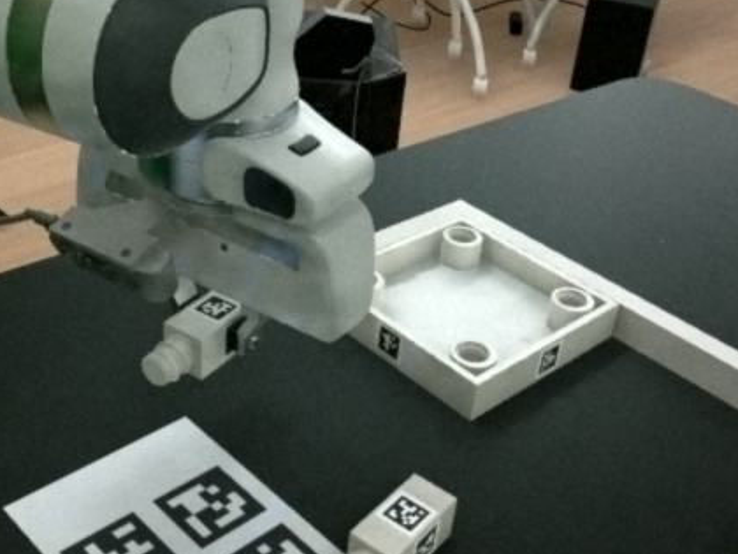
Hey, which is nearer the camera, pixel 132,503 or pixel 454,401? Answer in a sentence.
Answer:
Of pixel 132,503 and pixel 454,401, the camera is closer to pixel 132,503.
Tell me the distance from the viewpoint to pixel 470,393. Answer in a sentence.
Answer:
The depth at pixel 470,393 is 67.0 cm.
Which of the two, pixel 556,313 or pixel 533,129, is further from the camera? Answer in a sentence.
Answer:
Of pixel 556,313 and pixel 533,129, the one with the larger depth is pixel 533,129.
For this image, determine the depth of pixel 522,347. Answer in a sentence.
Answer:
The depth of pixel 522,347 is 74.4 cm.
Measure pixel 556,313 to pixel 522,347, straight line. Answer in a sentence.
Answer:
As the crow flies, pixel 556,313 to pixel 522,347 is 3.8 cm.
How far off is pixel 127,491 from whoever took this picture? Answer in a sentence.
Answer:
In camera coordinates, pixel 127,491 has a depth of 59.7 cm.
